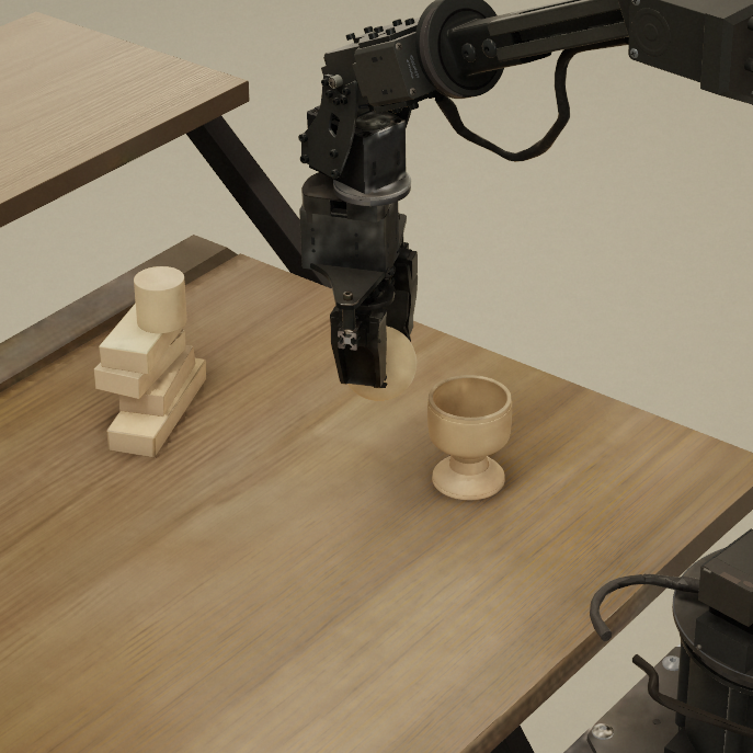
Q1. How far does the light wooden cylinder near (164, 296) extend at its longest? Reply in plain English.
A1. My estimate is 4.0 centimeters.

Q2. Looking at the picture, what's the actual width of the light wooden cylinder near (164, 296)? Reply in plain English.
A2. Somewhere near 2.9 centimeters.

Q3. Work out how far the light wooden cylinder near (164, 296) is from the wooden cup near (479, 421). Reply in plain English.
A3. That's roughly 20.4 centimeters.

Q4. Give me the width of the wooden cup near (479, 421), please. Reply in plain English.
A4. 4.4 centimeters or so.

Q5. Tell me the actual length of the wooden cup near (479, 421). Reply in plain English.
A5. around 7.1 centimeters

